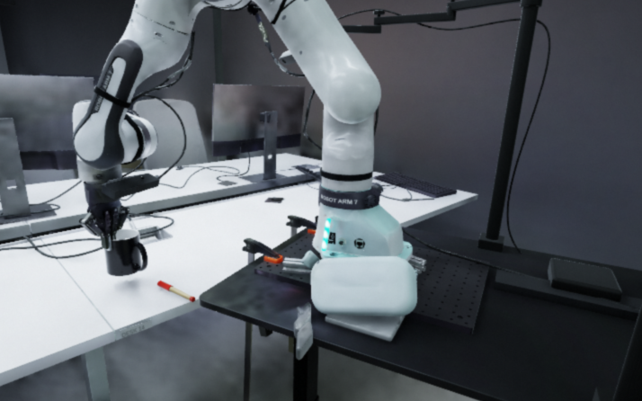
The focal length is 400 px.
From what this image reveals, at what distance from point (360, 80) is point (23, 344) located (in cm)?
83.7

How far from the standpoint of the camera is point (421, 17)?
1.110 metres

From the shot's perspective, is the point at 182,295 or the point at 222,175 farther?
the point at 222,175

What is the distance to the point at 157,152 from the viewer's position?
269.3 centimetres

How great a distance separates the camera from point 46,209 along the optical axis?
1.594 metres

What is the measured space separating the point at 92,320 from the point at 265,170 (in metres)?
1.353

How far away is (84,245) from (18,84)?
651 mm

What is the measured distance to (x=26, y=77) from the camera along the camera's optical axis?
56.64 inches

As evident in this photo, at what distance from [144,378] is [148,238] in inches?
28.81

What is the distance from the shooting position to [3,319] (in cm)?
88.8

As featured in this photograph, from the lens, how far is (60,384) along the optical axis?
1699 millimetres

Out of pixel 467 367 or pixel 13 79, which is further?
pixel 13 79

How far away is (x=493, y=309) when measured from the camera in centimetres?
76.0

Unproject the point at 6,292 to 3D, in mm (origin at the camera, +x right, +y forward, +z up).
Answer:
(-776, 998, -228)

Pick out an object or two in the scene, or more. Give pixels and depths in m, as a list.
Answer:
- white rounded block (381, 295): 0.659 m
- mug (125, 245): 0.993 m
- keyboard (409, 182): 2.180 m
- screen (280, 116): 2.189 m

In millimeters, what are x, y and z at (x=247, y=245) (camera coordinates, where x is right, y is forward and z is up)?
(-170, 933, -103)

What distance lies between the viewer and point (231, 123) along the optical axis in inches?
78.66
